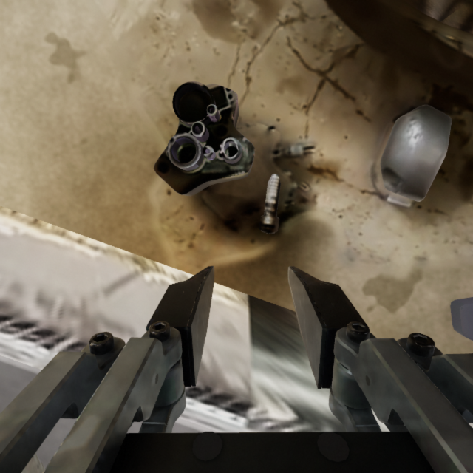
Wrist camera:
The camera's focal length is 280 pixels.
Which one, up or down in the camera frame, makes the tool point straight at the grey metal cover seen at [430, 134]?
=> up
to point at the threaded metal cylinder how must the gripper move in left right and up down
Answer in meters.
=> right 0.022, up 0.013
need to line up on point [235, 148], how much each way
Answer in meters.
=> left 0.011, up 0.058
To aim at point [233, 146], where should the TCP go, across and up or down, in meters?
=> left 0.013, up 0.060
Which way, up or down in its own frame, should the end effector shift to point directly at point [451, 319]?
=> down
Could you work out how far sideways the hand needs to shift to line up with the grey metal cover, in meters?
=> right 0.153
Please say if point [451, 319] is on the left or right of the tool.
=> right
